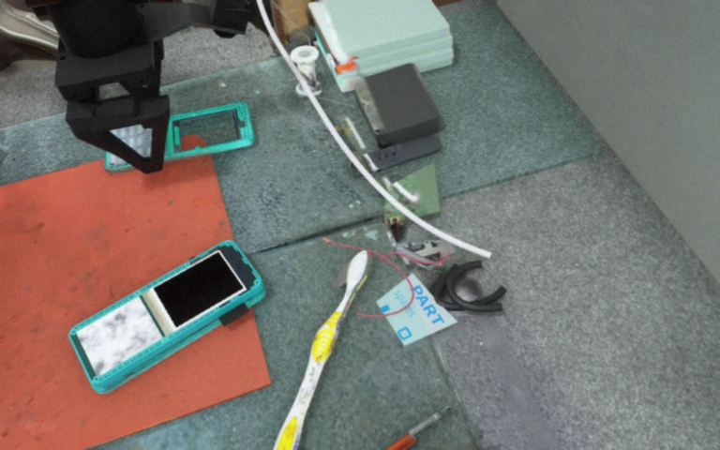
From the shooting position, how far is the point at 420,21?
0.567 m

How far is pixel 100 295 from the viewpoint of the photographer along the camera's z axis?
45.1cm

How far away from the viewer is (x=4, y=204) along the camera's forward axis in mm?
511

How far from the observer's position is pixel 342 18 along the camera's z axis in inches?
22.74

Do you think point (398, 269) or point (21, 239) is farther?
point (21, 239)

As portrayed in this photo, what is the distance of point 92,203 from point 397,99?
0.262 metres

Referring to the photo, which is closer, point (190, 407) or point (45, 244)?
point (190, 407)

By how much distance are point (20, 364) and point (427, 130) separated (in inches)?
13.66

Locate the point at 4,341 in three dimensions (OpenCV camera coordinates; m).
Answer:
(-0.244, 0.080, 0.433)

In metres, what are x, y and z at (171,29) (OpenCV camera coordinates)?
(-0.132, -0.137, 0.442)

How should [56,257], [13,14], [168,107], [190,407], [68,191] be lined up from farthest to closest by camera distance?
[13,14]
[68,191]
[56,257]
[168,107]
[190,407]

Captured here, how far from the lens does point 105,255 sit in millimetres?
473

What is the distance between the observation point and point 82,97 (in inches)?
16.83

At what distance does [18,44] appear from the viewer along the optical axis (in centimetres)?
122.3

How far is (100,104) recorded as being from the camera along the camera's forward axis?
43.8 centimetres

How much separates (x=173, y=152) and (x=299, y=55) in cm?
13.7

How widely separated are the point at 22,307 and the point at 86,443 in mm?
122
